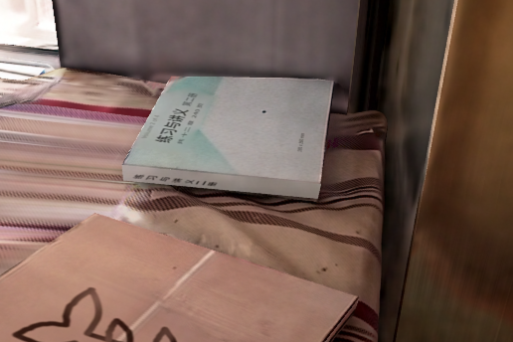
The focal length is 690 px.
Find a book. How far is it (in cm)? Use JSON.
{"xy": [215, 137], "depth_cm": 53.5}
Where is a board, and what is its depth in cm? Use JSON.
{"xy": [127, 304], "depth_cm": 38.3}
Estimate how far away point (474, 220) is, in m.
0.561
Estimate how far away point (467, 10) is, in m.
0.472
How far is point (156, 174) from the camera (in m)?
0.500
